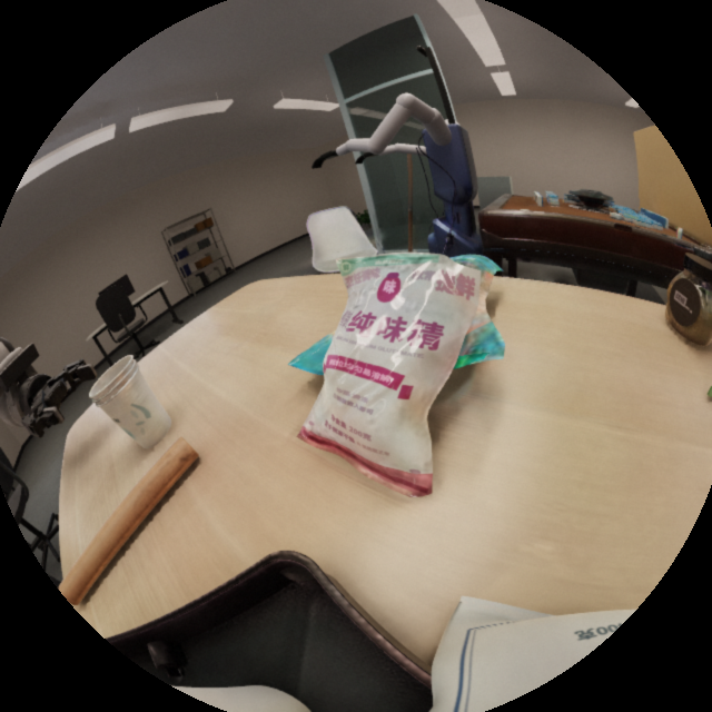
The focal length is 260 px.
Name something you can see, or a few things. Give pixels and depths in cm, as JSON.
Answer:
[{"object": "cup", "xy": [139, 398], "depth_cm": 21.0}, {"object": "wooden rolling pin", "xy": [175, 466], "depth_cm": 17.6}]

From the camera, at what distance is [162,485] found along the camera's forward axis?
0.164m

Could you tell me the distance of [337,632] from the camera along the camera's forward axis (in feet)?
0.251

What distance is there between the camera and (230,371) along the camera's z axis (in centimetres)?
32.0

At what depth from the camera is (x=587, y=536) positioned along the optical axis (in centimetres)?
7.8

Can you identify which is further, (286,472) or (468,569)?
(286,472)

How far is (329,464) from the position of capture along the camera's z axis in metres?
0.175

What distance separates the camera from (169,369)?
38.7cm

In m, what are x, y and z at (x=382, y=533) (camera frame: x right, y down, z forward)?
(0.015, 0.102, 0.125)

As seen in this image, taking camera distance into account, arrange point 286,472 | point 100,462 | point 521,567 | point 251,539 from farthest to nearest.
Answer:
point 100,462 > point 286,472 > point 251,539 > point 521,567

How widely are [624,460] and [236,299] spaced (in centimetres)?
74.3

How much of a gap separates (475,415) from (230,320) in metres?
0.478

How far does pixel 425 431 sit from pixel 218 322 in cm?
51.1

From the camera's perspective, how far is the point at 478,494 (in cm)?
12.8

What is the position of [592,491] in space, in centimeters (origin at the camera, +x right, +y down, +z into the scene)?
(14.4, 8.2, 9.7)

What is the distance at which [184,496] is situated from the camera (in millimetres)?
169

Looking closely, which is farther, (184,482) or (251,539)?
(184,482)

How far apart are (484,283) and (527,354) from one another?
0.289 feet
